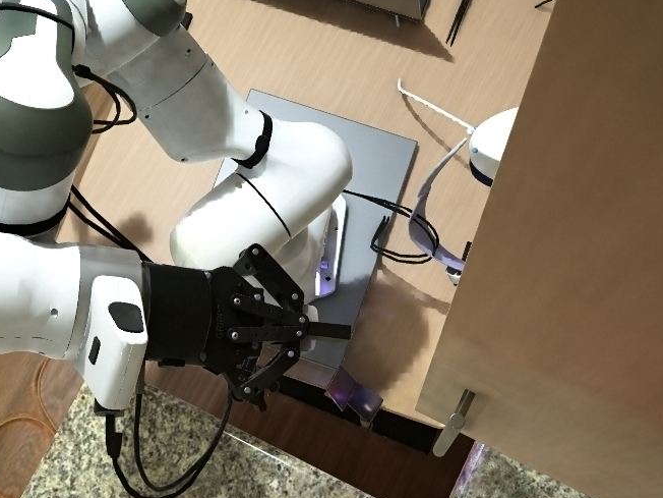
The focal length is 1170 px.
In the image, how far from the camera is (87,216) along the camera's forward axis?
1831 millimetres

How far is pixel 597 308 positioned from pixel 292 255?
1004 mm

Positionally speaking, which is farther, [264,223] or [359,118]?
[359,118]

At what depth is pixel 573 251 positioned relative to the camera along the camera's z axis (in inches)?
19.65

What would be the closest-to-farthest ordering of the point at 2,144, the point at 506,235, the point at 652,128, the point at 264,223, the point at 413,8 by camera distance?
the point at 652,128 → the point at 506,235 → the point at 2,144 → the point at 264,223 → the point at 413,8

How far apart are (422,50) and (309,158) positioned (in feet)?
1.824

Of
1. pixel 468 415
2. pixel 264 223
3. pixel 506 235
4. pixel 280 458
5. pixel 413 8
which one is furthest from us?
pixel 413 8

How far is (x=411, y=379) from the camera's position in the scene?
5.755ft

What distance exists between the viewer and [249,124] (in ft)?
4.514

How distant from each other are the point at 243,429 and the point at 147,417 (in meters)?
0.860

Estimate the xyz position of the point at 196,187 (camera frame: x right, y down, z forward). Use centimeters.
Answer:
(-21.2, -9.6, 184.0)

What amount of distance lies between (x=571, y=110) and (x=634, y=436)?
17.59 inches

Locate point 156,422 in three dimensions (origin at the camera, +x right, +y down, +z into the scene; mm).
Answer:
(-257, 253, 1714)

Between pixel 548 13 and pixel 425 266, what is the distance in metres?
0.474

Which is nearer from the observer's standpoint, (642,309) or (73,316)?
(642,309)

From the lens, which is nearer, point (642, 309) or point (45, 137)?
point (642, 309)

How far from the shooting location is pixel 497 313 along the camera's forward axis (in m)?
0.651

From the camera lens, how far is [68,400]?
8.477 feet

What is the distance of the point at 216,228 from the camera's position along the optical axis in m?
1.392

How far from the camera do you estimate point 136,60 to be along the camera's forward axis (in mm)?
1290

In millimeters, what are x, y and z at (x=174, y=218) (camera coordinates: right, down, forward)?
(-245, -48, 1828)

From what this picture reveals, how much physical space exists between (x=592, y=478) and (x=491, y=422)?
0.103 meters

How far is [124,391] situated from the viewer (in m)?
0.824
